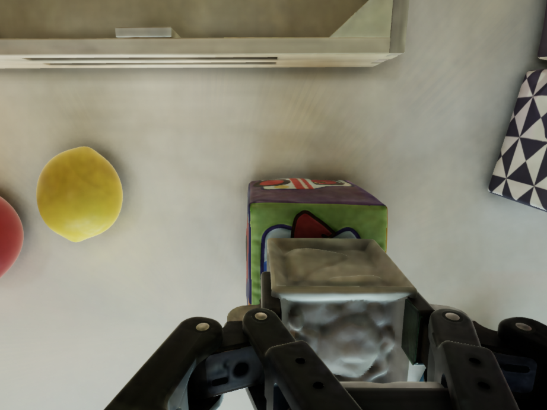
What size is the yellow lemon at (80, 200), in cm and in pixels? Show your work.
Actual size ≈ 5.7 cm
Opposite edges: (63, 152), (94, 236)
Size in pixels = √((94 − 63)² + (236 − 152)²) = 90 px
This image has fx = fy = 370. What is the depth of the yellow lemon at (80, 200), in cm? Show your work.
Distance from the camera = focal length × actual size ÷ size in pixels = 370 × 5.7 ÷ 90 = 23.4 cm
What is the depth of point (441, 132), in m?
0.26
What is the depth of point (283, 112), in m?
0.26
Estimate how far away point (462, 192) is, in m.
0.27
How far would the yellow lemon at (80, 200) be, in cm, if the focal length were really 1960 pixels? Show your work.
Distance from the camera = focal length × actual size ÷ size in pixels = 1960 × 5.7 ÷ 90 = 124.1 cm
